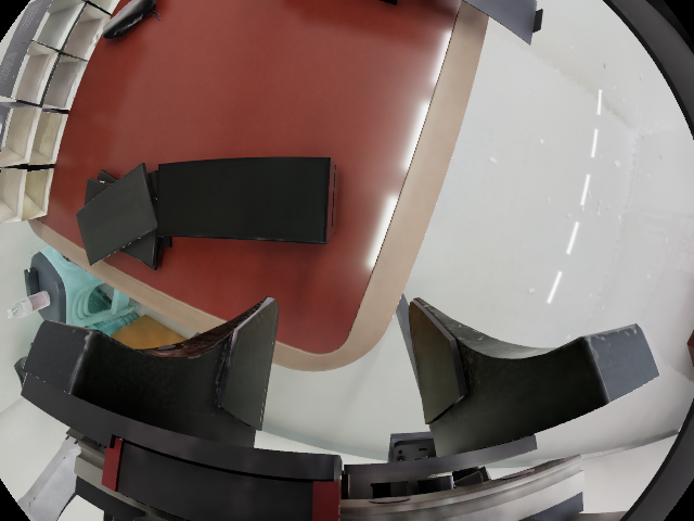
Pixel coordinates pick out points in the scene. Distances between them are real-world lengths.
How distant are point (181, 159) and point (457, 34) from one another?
39.8cm

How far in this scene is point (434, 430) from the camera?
0.105 m

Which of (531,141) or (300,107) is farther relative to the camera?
(531,141)

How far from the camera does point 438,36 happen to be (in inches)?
10.53

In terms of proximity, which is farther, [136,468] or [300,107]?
[300,107]

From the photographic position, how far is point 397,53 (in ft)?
0.909

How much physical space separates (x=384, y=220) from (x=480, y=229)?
3.029ft

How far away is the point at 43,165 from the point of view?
0.995 ft

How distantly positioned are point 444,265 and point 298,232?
99.0cm

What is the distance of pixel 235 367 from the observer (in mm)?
86

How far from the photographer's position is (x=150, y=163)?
1.040 ft

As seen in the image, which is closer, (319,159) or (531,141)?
(319,159)

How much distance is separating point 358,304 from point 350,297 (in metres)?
0.013

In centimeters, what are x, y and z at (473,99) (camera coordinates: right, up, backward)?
(52.9, 67.5, -96.9)

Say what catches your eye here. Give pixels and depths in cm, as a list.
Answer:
- flat black slab [121, 223]: 29.1 cm
- black rectangular box [254, 190]: 23.1 cm
- clear water bottle [38, 304]: 58.9 cm

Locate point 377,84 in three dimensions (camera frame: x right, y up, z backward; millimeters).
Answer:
(37, 208, -288)

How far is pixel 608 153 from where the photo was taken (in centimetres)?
95.4

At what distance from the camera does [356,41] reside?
27.6 centimetres
